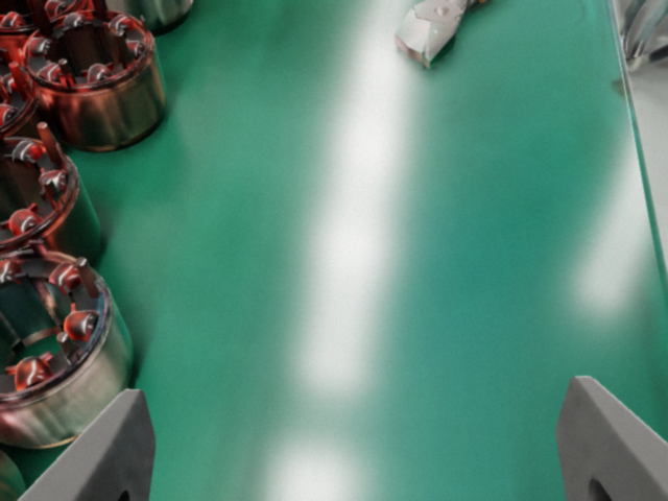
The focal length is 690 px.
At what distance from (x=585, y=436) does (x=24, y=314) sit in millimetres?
167

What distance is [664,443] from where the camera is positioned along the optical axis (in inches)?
3.47

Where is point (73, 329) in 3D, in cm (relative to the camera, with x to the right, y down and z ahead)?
(-6.9, 2.1, 18.2)

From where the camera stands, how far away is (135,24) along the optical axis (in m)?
0.269

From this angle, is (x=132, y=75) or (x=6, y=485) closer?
(x=6, y=485)

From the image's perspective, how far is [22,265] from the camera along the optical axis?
199mm

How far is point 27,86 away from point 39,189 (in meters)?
0.036

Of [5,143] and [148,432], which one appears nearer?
[148,432]

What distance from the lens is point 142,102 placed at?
26.0cm

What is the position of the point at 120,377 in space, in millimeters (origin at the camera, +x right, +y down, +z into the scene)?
(-61, 36, 199)

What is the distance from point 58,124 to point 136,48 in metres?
0.041

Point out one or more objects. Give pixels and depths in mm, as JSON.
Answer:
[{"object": "pliers", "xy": [419, 39], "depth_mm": 300}, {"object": "copper wound stator", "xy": [116, 57], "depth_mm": 278}]

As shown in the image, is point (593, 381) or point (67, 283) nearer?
point (593, 381)

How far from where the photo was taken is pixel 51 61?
260 mm

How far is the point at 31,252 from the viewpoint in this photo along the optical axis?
199mm

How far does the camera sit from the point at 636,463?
85mm

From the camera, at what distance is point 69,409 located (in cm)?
18.4

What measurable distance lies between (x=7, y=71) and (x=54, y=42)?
0.021m
